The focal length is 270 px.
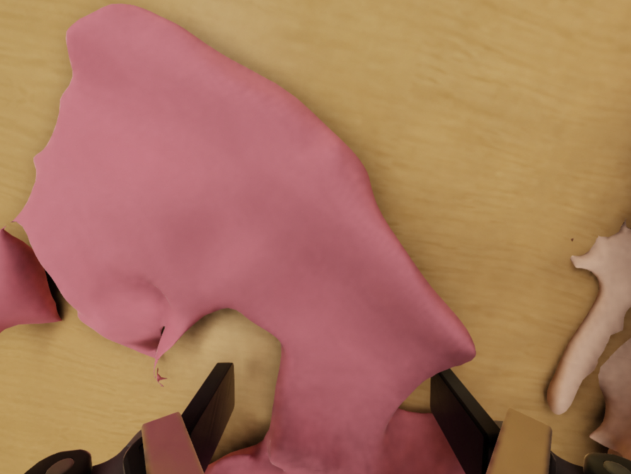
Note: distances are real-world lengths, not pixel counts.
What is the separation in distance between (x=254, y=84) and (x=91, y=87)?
6.7 centimetres

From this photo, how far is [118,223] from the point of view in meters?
0.100

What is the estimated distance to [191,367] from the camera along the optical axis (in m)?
0.135

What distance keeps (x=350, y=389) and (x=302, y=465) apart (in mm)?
35

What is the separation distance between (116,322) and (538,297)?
200 mm

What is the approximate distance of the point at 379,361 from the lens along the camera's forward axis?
0.105m

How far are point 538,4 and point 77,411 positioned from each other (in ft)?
0.953

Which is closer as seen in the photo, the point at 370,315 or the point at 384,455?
the point at 370,315

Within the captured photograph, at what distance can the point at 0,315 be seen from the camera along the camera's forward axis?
11.1 cm

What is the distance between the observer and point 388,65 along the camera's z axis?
4.59 inches

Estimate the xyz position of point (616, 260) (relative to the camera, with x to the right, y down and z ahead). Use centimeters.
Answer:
(14.4, 1.1, 12.5)

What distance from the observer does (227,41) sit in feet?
0.378

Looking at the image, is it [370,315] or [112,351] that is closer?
[370,315]

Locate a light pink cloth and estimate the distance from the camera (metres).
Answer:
(622, 268), 0.126 metres

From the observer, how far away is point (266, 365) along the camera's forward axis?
0.135 meters

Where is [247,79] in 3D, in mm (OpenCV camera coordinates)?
(-23, -53, 89)

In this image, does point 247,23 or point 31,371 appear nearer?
point 247,23

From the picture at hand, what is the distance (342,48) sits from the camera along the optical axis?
0.116 m
